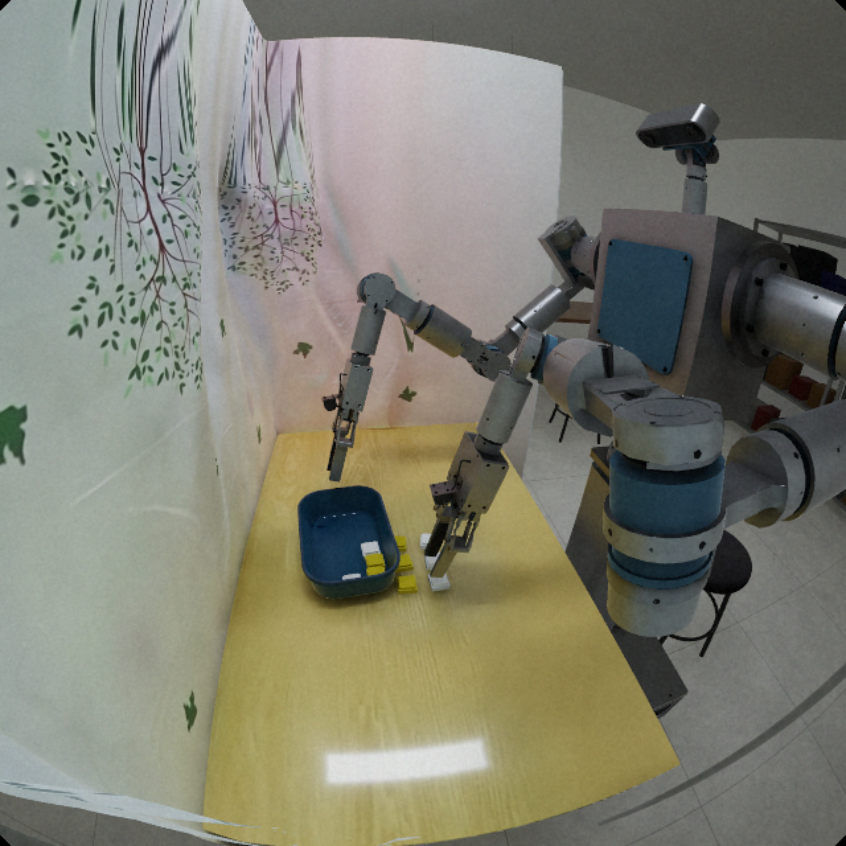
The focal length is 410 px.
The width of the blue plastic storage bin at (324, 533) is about 16.2 cm.
